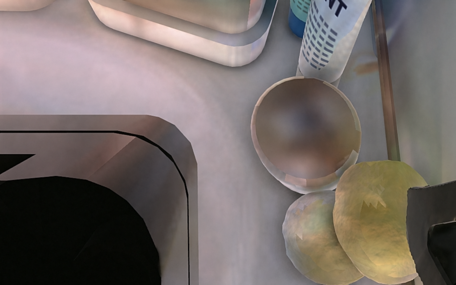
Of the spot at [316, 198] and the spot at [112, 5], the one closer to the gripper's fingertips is the spot at [316, 198].
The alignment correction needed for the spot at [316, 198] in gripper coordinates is 4.9 cm to the right and 3.4 cm down.
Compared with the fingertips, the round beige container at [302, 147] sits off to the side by 4.3 cm to the right.
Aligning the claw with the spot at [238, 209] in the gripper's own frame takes 0.9 cm to the right and 5.5 cm down.
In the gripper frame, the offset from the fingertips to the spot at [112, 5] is 7.1 cm to the left, 7.2 cm up and 20.1 cm forward.
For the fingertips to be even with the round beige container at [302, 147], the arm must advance 13.9 cm.
